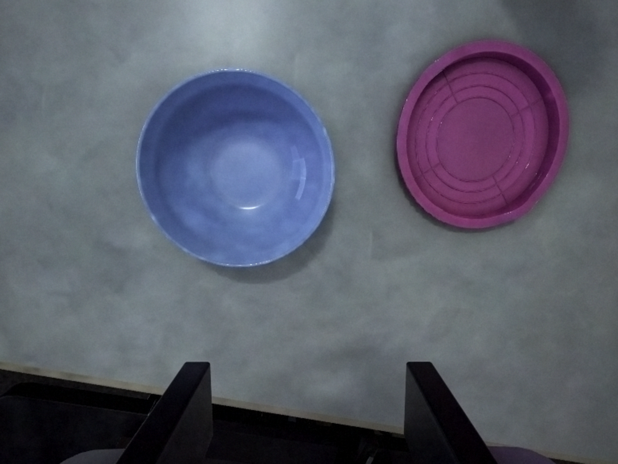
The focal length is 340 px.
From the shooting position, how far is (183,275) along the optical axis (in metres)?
0.348

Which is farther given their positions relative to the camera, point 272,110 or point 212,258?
point 272,110

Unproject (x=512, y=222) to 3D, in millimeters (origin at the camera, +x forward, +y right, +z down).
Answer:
(373, 223, -10)

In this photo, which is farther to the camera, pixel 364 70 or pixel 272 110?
pixel 364 70

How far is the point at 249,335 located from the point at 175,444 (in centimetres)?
31.1

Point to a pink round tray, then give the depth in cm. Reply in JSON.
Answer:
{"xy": [502, 148], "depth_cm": 35.3}

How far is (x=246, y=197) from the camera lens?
13.16 inches

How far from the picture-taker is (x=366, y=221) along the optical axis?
35.6 centimetres

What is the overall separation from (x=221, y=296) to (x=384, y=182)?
20.5cm

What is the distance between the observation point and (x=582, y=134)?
362 mm

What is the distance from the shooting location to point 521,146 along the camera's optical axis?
355mm

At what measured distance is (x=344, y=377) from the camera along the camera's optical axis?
390 millimetres

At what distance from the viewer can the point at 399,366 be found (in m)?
0.394

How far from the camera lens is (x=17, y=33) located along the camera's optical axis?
0.293 meters

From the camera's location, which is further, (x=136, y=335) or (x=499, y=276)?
(x=499, y=276)

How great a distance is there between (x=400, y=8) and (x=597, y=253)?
346 millimetres

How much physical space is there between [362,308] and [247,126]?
8.77 inches

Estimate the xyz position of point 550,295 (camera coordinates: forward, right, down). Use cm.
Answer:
(39.6, 27.9, 7.3)

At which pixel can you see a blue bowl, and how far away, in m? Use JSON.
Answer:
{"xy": [240, 200], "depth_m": 0.334}
